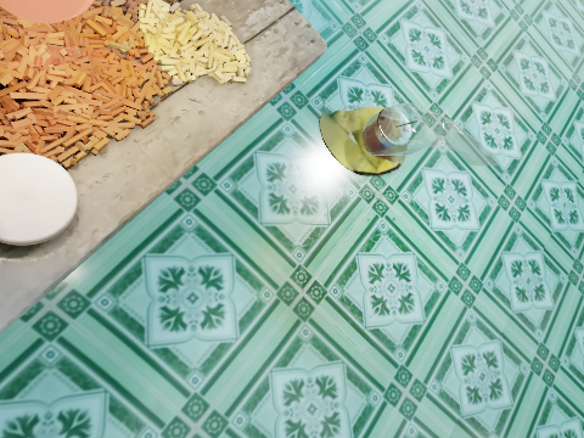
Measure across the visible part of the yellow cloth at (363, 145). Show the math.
Physical span ≈ 17.5 cm
Endpoints: (346, 109), (377, 175)
Span in the image = √((377 - 346)² + (175 - 109)²) = 73 px
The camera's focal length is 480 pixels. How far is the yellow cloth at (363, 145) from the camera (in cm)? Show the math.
Distance from the camera = focal length × physical span / span in the image = 480 × 17.5 / 73 = 115.1 cm
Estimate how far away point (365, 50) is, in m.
1.243
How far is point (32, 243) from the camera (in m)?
0.494
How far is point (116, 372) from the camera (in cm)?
78.3
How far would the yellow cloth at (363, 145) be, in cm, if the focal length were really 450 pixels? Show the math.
Distance from the camera = focal length × physical span / span in the image = 450 × 17.5 / 73 = 107.9 cm
